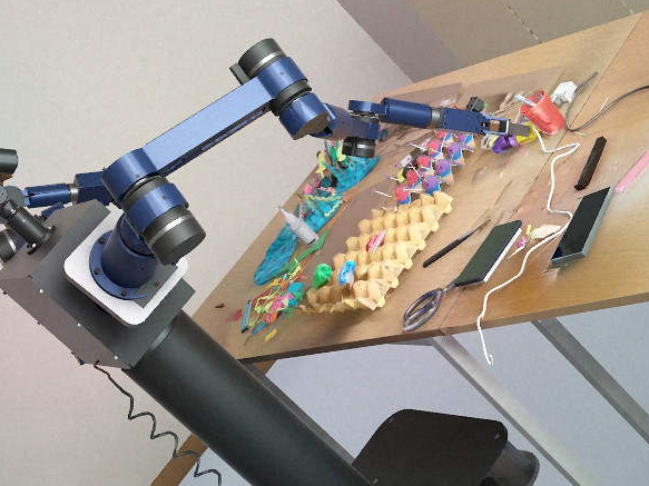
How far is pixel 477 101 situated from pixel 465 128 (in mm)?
71

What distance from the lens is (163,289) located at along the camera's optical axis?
2210 mm

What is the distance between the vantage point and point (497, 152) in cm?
265.1

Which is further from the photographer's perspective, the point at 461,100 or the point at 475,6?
the point at 475,6

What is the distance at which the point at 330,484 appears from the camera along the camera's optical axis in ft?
8.255

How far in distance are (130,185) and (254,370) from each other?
148.3 cm

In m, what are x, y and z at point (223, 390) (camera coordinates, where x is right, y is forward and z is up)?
(-0.186, 2.430, -0.272)

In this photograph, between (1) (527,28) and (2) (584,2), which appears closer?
(2) (584,2)

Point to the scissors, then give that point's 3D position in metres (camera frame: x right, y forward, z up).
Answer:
(430, 306), at (0.188, 2.346, -0.113)

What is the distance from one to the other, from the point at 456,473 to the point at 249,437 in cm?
41.1

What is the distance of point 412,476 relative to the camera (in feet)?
8.716

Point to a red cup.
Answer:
(550, 120)

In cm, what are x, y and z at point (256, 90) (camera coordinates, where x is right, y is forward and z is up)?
(-10.7, 208.6, 24.1)

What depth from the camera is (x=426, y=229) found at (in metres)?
2.592

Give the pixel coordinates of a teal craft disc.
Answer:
(350, 181)

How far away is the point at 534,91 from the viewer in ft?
8.988

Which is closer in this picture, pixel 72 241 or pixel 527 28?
pixel 72 241

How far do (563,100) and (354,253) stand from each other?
53.1 cm

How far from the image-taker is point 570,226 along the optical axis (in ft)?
7.076

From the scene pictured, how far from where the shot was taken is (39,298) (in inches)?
90.79
